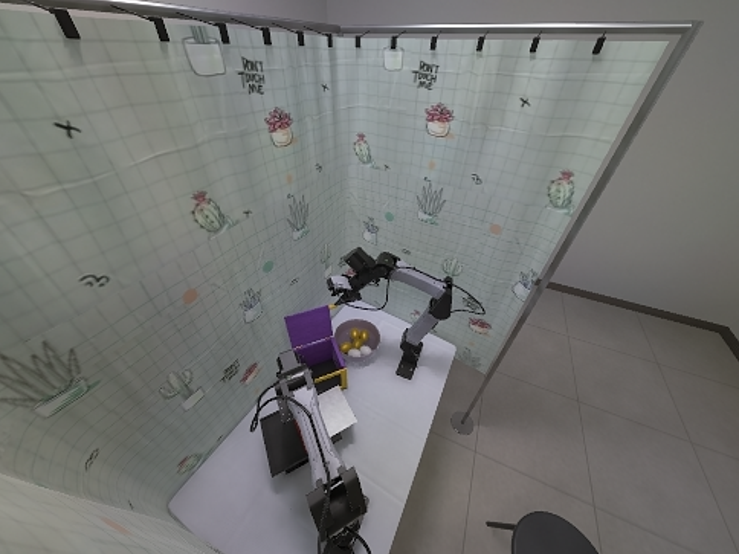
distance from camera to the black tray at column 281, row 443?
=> Approximately 851 millimetres
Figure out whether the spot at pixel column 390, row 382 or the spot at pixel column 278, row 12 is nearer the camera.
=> The spot at pixel column 390, row 382
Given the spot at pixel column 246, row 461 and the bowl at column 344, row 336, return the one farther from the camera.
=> The bowl at column 344, row 336
